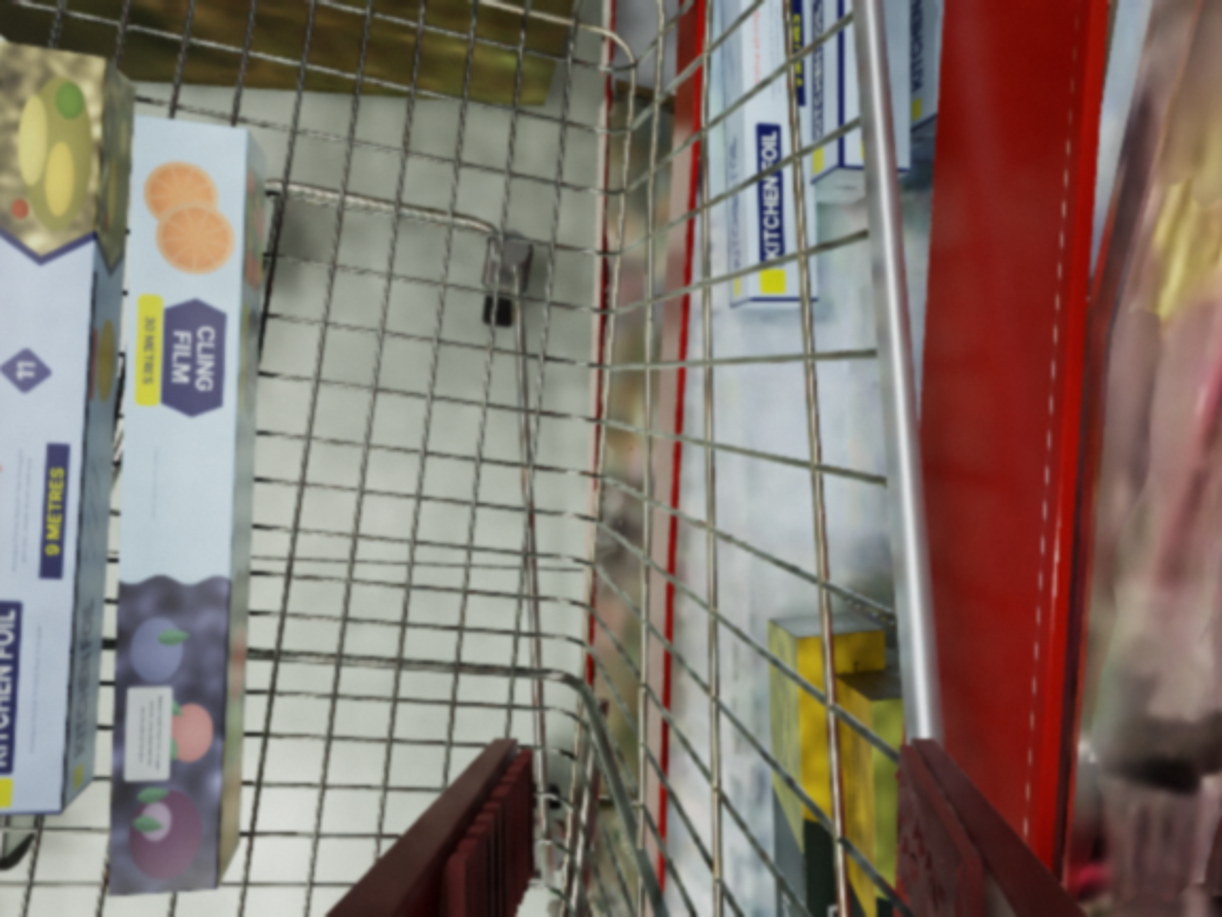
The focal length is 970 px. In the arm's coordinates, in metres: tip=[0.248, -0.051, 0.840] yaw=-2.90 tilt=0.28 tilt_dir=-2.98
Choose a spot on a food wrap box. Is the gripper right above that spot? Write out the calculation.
Food wrap box: pixel (181, 567)
Spot straight below the gripper: (500, 483)
Offset right in the picture ≈ -0.152 m
Offset up in the picture ≈ -0.002 m
Picture right, in the arm's axes = (cos(yaw), sin(yaw)) = (cos(-2.90), sin(-2.90)) = (-0.971, -0.239)
Picture up, in the arm's axes = (-sin(yaw), cos(yaw)) = (0.239, -0.971)
Move = offset right × picture right + offset up × picture up = -0.152 × (-0.971, -0.239) + (-0.002) × (0.239, -0.971) = (0.147, 0.038) m
Target = tip + move = (0.248, -0.051) + (0.147, 0.038) = (0.395, -0.013) m
Distance to move = √(0.147² + 0.038²) = 0.152 m
Lined up (within 0.02 m)? 0.152 ≥ 0.02, so no
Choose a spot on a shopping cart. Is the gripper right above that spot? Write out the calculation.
Shopping cart: pixel (919, 631)
Spot straight below the gripper: (500, 483)
Offset right in the picture ≈ 0.056 m
Offset up in the picture ≈ 0.016 m (measured in the arm's xy plane; from this camera angle, the point appears below the landing spot)
Picture right, in the arm's axes = (cos(yaw), sin(yaw)) = (cos(-2.90), sin(-2.90)) = (-0.971, -0.239)
Picture up, in the arm's axes = (-sin(yaw), cos(yaw)) = (0.239, -0.971)
Move = offset right × picture right + offset up × picture up = 0.056 × (-0.971, -0.239) + 0.016 × (0.239, -0.971) = (-0.051, -0.029) m
Target = tip + move = (0.248, -0.051) + (-0.051, -0.029) = (0.197, -0.080) m
Distance to move = √((-0.051)² + (-0.029)²) = 0.059 m
Lined up (within 0.02 m)? 0.059 ≥ 0.02, so no
